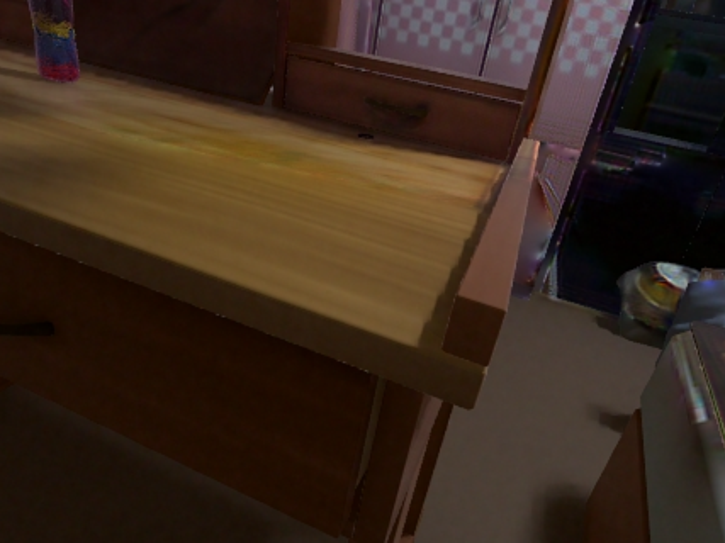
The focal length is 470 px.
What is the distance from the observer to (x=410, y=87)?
0.501 meters

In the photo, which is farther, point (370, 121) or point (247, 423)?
point (370, 121)

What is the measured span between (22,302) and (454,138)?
15.87 inches

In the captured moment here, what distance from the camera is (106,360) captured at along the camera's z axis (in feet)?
0.828

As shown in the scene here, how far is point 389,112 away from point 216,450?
0.398 metres

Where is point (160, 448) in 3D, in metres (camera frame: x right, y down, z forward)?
(-0.110, 0.097, 0.263)

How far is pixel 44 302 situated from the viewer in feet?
0.835

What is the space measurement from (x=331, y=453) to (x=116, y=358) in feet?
0.407

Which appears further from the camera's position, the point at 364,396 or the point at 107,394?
the point at 107,394

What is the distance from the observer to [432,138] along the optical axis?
20.11 inches

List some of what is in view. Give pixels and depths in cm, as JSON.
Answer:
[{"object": "plastic bottle", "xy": [53, 11], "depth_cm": 45.7}, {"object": "small wooden drawer", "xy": [396, 104], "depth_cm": 51.3}]

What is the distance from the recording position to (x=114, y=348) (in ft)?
0.807

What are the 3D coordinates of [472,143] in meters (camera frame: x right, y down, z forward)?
(0.118, -0.138, 0.496)

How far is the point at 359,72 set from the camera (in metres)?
0.517

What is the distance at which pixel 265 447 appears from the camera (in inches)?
9.00

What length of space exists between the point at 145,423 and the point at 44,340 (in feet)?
0.238

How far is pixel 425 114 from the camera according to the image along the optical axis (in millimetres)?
501

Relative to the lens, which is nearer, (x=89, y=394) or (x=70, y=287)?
(x=70, y=287)
